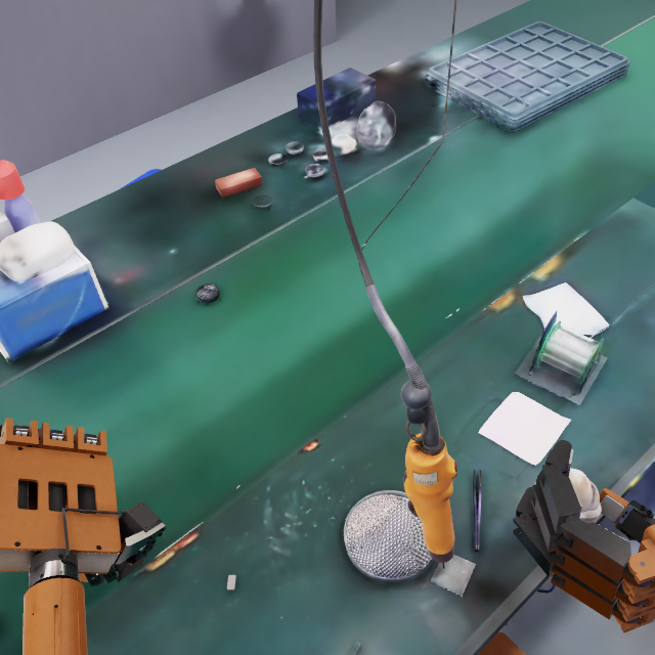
How far are the round grey screw tray at <387, 563> and the trays at <574, 67> from each other? (in metres)
1.218
What's the distance between the small square sheet at <449, 576> and pixel <402, 294>? (in metres)
0.472
Pixel <205, 523> closer than pixel <555, 519>?
nope
